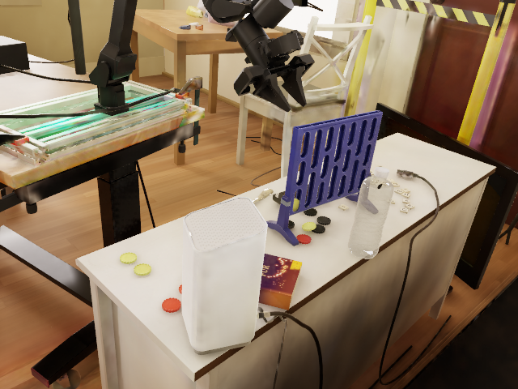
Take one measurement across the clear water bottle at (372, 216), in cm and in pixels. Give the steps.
Physical size ≈ 6.0 cm
Edges: (355, 213), (385, 220)
Size in pixels = √((385 − 355)² + (220 − 213)²) = 31 px
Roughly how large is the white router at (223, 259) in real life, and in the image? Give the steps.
Physical size ≈ 22.6 cm
Edges: (222, 350), (225, 201)
Size in pixels = √((225 − 222)² + (350 − 201)²) = 149 px
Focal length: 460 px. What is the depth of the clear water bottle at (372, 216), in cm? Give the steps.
Distance from the camera = focal length × physical size / size in pixels = 460 × 6.0 / 31 = 89.0 cm
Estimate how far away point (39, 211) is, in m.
2.144
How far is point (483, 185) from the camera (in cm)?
145.6
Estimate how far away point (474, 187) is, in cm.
139.1
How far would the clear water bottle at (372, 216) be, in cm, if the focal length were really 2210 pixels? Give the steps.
Distance from the camera = focal length × physical size / size in pixels = 2210 × 6.0 / 31 = 427.7 cm
